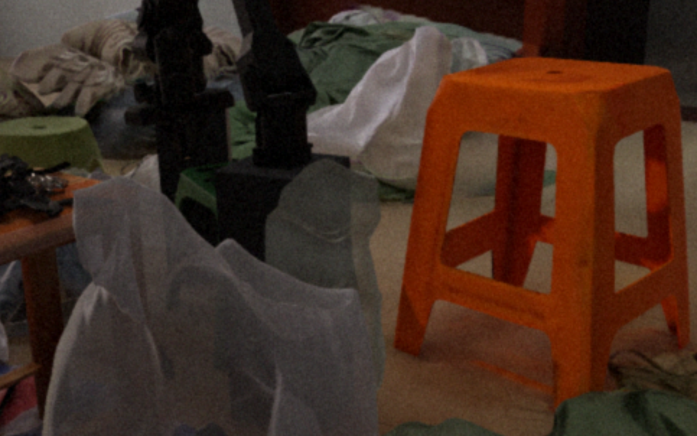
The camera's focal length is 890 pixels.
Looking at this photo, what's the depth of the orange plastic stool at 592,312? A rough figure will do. 131 cm
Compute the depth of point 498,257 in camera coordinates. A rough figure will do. 177 cm
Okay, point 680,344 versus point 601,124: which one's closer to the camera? Point 601,124
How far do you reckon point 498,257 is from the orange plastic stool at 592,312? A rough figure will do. 47 cm
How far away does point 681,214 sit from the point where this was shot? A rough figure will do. 149 cm
